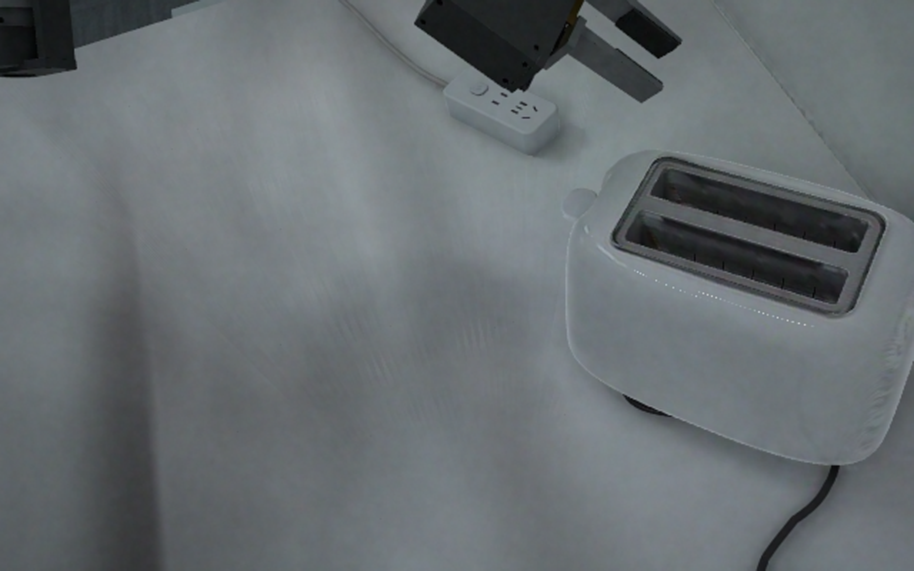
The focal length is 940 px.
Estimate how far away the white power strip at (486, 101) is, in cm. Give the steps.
True size ~ 12.1 cm
Edge pixels: (449, 83), (555, 136)
Size in pixels = sqrt((555 - 449)**2 + (136 - 83)**2) = 119 px
Depth = focal length * true size / size in pixels = 940 * 12.1 / 119 = 95.6 cm
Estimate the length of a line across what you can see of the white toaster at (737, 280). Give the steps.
True size ~ 18.4 cm
Edge pixels: (696, 425), (768, 171)
Size in pixels = sqrt((768 - 696)**2 + (425 - 171)**2) = 264 px
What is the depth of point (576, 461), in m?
0.704
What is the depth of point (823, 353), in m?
0.560
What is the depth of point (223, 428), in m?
0.774
